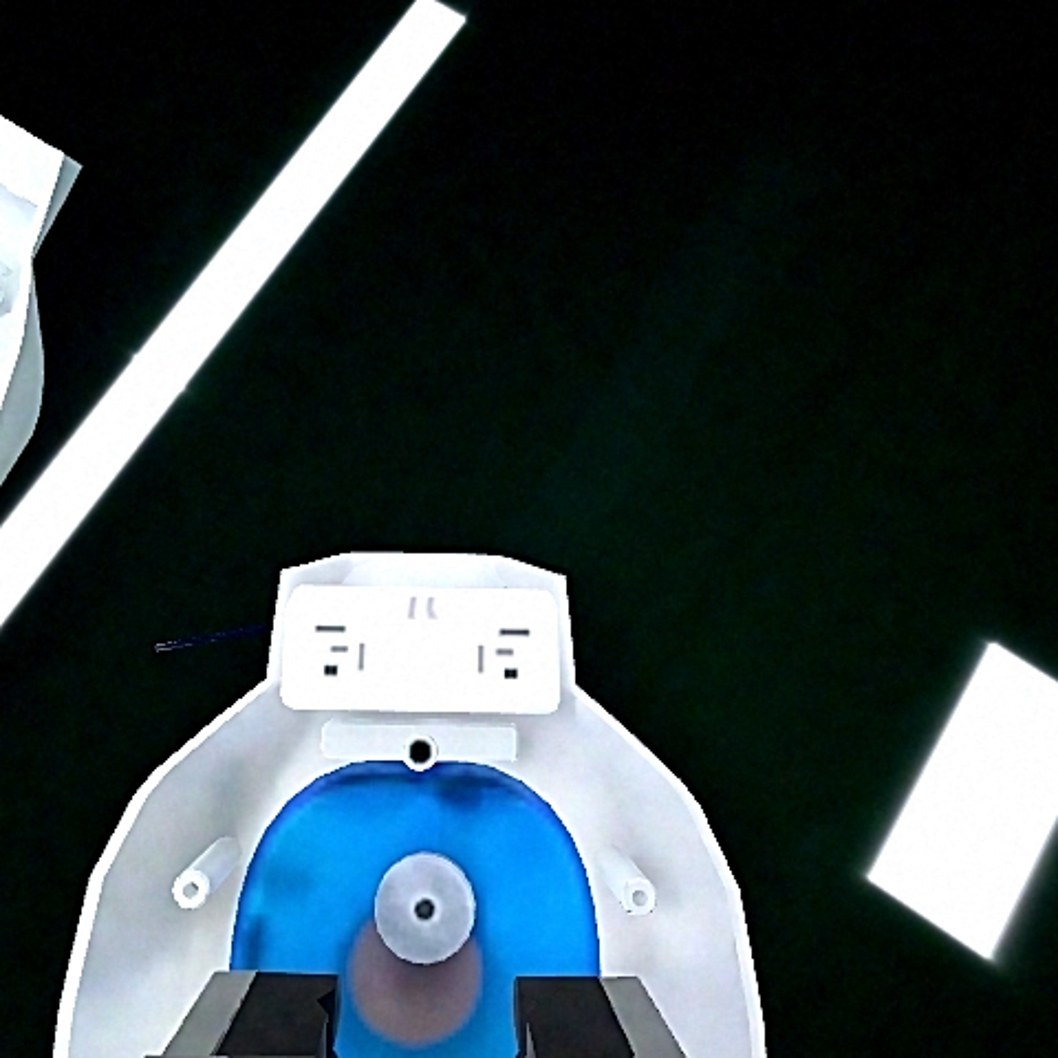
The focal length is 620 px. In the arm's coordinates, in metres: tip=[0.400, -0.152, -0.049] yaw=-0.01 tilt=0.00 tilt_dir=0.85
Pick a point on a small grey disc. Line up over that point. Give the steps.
Small grey disc: pixel (408, 900)
Spot straight below the gripper: (427, 939)
Gap right in the picture ~ -0.003 m
Gap up in the picture ~ 0.006 m
Picture right, in the arm's axes = (cos(yaw), sin(yaw)) = (cos(-0.01), sin(-0.01)) = (1.000, -0.010)
Picture up, in the arm's axes = (-sin(yaw), cos(yaw)) = (0.010, 1.000)
Move = gap right * picture right + gap up * picture up = -0.003 * (1.000, -0.010) + 0.006 * (0.010, 1.000) = (-0.003, 0.006) m
Goal = tip + move = (0.400, -0.152) + (-0.003, 0.006) = (0.397, -0.146) m
Distance to move = sqrt((-0.003)**2 + 0.006**2) = 0.007 m
Lined up before moving (within 0.02 m)? 0.007 < 0.02, so yes
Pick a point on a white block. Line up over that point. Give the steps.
White block: pixel (455, 646)
Spot straight below the gripper: (427, 939)
Gap right in the picture ~ 0.003 m
Gap up in the picture ~ 0.046 m
Picture right, in the arm's axes = (cos(yaw), sin(yaw)) = (cos(-0.01), sin(-0.01)) = (1.000, -0.010)
Picture up, in the arm's axes = (-sin(yaw), cos(yaw)) = (0.010, 1.000)
Move = gap right * picture right + gap up * picture up = 0.003 * (1.000, -0.010) + 0.046 * (0.010, 1.000) = (0.003, 0.046) m
Goal = tip + move = (0.400, -0.152) + (0.003, 0.046) = (0.403, -0.106) m
Distance to move = sqrt(0.003**2 + 0.046**2) = 0.046 m
Lined up before moving (within 0.02 m)? 0.046 >= 0.02, so no
